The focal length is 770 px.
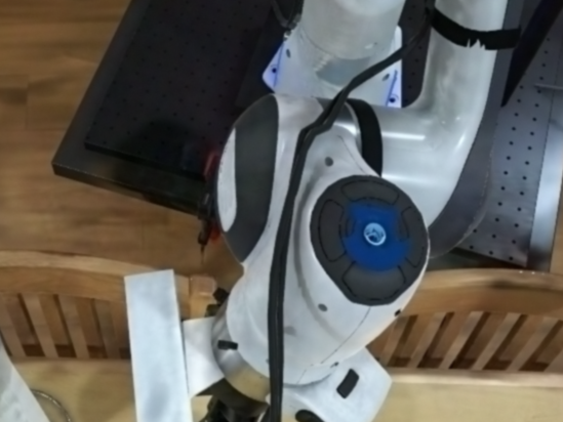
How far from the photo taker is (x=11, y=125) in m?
1.96

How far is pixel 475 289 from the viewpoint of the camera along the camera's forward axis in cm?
92.7

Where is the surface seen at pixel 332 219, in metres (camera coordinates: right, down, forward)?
(0.026, 0.005, 0.410)

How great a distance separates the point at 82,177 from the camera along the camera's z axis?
1050mm

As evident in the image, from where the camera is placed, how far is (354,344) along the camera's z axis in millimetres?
445

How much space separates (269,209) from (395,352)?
2.174 feet

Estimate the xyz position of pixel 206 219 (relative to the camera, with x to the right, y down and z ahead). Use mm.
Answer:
(-97, 11, 1001)

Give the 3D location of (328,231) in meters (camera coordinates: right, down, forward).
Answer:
(0.024, 0.011, 0.408)

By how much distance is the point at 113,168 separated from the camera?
41.07 inches

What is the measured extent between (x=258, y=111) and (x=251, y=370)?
0.17 m

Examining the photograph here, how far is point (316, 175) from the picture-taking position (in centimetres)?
43.7

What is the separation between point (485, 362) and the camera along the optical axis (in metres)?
1.78

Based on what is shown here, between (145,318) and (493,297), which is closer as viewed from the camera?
(145,318)

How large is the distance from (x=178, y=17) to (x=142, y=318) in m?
0.72

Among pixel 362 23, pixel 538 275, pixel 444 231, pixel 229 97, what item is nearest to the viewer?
pixel 444 231

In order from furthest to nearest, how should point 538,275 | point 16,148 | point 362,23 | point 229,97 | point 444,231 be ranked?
point 16,148 > point 229,97 > point 538,275 > point 362,23 > point 444,231

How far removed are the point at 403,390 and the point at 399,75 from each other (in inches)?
16.38

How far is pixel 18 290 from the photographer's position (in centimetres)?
91.1

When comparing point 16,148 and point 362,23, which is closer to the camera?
point 362,23

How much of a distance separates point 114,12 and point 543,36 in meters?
1.45

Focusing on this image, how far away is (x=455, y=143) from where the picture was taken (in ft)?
1.65

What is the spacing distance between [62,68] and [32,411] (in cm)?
144.2
